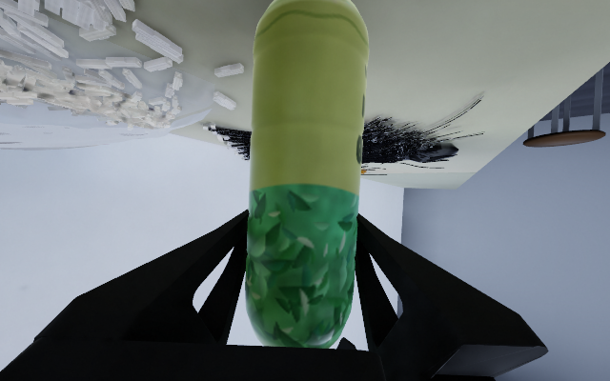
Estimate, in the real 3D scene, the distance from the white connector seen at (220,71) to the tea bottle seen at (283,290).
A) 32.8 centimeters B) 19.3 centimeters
B
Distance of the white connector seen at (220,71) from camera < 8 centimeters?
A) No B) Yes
A
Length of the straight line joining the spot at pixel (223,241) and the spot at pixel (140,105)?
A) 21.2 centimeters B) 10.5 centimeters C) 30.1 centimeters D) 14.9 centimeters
C
